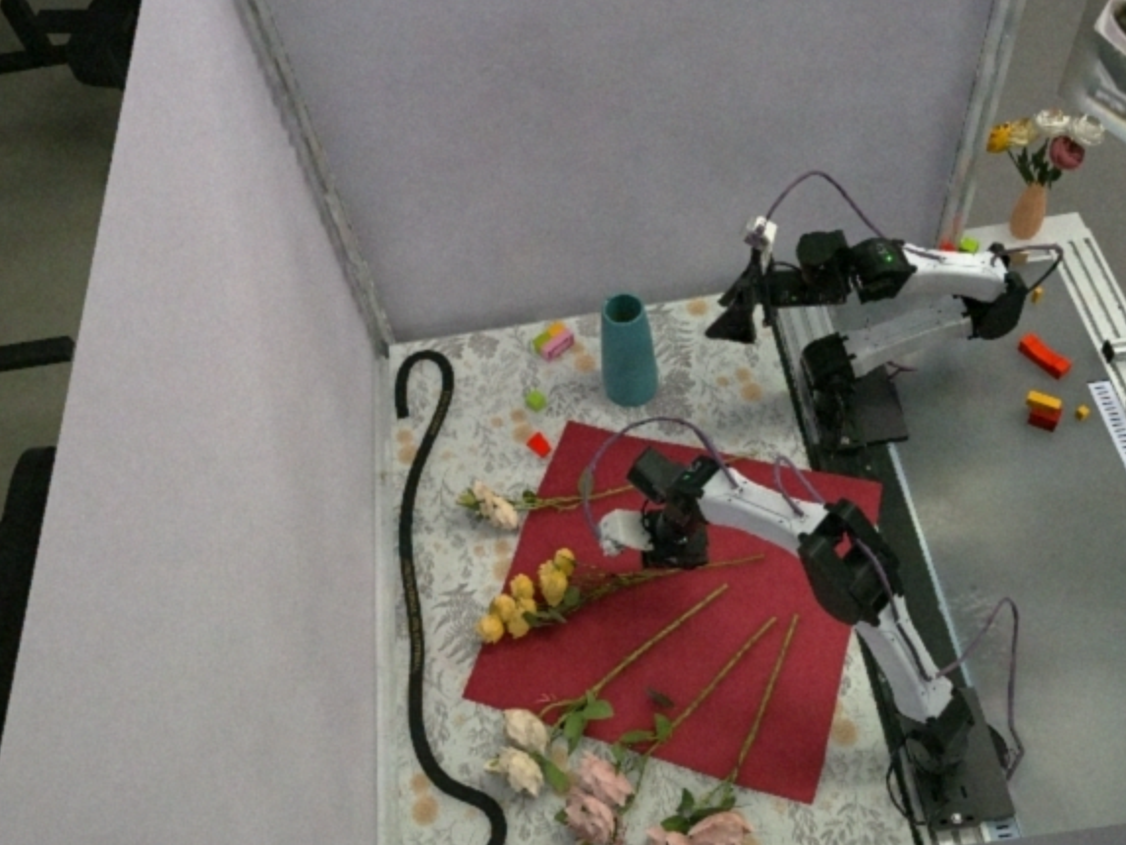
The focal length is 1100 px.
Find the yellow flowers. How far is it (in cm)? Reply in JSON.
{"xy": [523, 619], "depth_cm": 166.9}
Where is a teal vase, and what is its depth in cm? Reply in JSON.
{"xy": [619, 370], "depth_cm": 185.1}
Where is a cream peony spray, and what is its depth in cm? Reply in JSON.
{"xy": [509, 765], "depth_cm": 153.4}
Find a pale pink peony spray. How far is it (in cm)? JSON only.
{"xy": [594, 826], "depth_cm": 147.5}
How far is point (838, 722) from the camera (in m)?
1.591
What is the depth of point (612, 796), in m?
1.503
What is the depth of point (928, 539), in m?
1.738
